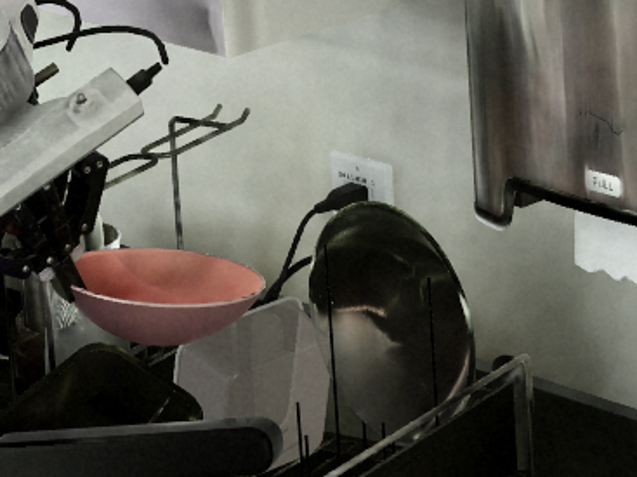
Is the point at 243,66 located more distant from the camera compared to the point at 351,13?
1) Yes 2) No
1
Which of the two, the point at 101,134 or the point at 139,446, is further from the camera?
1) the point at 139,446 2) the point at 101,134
2
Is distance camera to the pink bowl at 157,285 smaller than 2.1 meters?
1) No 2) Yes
1
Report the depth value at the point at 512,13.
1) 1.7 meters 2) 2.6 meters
2
